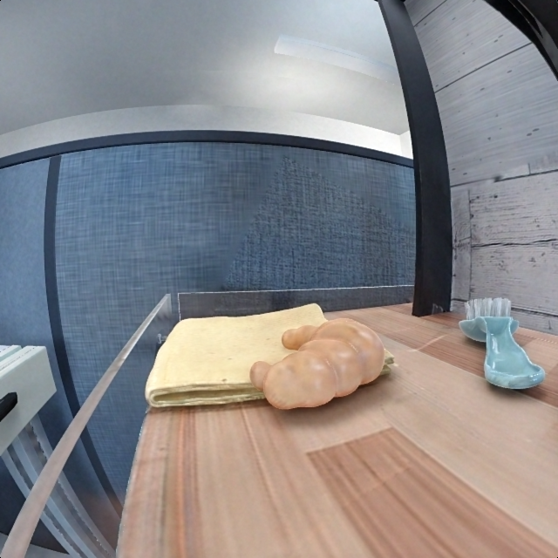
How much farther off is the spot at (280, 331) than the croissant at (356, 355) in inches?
3.0 inches.
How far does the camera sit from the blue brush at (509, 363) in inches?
3.7 inches.
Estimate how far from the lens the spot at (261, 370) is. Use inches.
3.6 inches.
